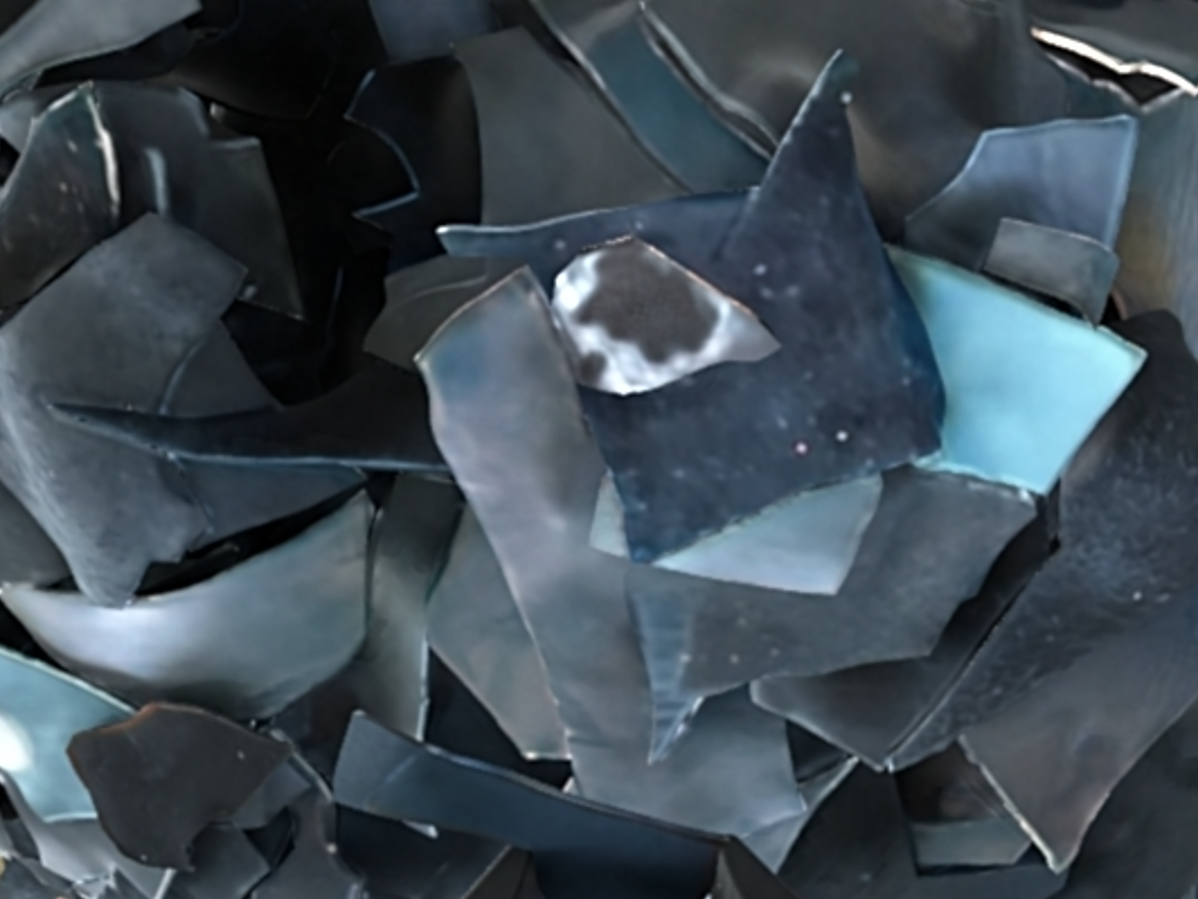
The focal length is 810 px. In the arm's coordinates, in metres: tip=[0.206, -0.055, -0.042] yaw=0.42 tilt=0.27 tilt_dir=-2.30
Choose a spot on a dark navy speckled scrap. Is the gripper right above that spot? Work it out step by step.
Dark navy speckled scrap: at (778, 422)
Going straight down, the gripper lands at: (675, 707)
Error right in the picture ≈ 0.015 m
Error up in the picture ≈ 0.058 m
Picture right, in the arm's axes = (cos(yaw), sin(yaw)) = (cos(0.42), sin(0.42)) = (0.913, 0.408)
Picture up, in the arm's axes = (-sin(yaw), cos(yaw)) = (-0.408, 0.913)
Move = error right × picture right + error up × picture up = 0.015 × (0.913, 0.408) + 0.058 × (-0.408, 0.913) = (-0.010, 0.059) m
New position = tip + move = (0.206, -0.055) + (-0.010, 0.059) = (0.196, 0.004) m
Length of the move = √((-0.010)² + 0.059²) = 0.060 m
Lined up (within 0.02 m)? 0.060 ≥ 0.02, so no
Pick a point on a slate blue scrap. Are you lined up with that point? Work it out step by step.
Slate blue scrap: at (998, 226)
Going straight down, the gripper lands at: (675, 707)
Error right in the picture ≈ 0.043 m
Error up in the picture ≈ 0.087 m
Picture right, in the arm's axes = (cos(yaw), sin(yaw)) = (cos(0.42), sin(0.42)) = (0.913, 0.408)
Picture up, in the arm's axes = (-sin(yaw), cos(yaw)) = (-0.408, 0.913)
Move = error right × picture right + error up × picture up = 0.043 × (0.913, 0.408) + 0.087 × (-0.408, 0.913) = (0.004, 0.097) m
New position = tip + move = (0.206, -0.055) + (0.004, 0.097) = (0.210, 0.042) m
Length of the move = √(0.004² + 0.097²) = 0.097 m
Lined up (within 0.02 m)? 0.097 ≥ 0.02, so no
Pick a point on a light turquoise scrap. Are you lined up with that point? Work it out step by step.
Light turquoise scrap: at (994, 426)
Going straight down, the gripper lands at: (675, 707)
Error right in the picture ≈ 0.047 m
Error up in the picture ≈ 0.059 m
Picture right, in the arm's axes = (cos(yaw), sin(yaw)) = (cos(0.42), sin(0.42)) = (0.913, 0.408)
Picture up, in the arm's axes = (-sin(yaw), cos(yaw)) = (-0.408, 0.913)
Move = error right × picture right + error up × picture up = 0.047 × (0.913, 0.408) + 0.059 × (-0.408, 0.913) = (0.019, 0.073) m
New position = tip + move = (0.206, -0.055) + (0.019, 0.073) = (0.225, 0.018) m
Length of the move = √(0.019² + 0.073²) = 0.075 m
Lined up (within 0.02 m)? 0.075 ≥ 0.02, so no
